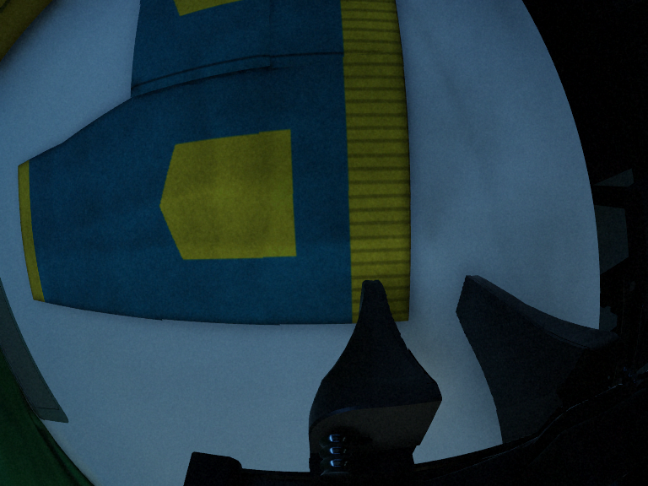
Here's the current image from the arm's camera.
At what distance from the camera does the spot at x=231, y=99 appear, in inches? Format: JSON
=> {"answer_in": 5.6}
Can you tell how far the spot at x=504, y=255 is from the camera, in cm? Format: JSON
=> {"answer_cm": 15.4}
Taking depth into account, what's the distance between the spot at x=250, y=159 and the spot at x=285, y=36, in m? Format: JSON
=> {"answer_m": 0.070}
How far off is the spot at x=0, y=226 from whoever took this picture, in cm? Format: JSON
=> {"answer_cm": 18.0}
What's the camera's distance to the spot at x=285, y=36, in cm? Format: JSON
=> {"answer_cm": 13.2}
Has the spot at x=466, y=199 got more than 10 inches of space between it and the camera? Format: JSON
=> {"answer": false}
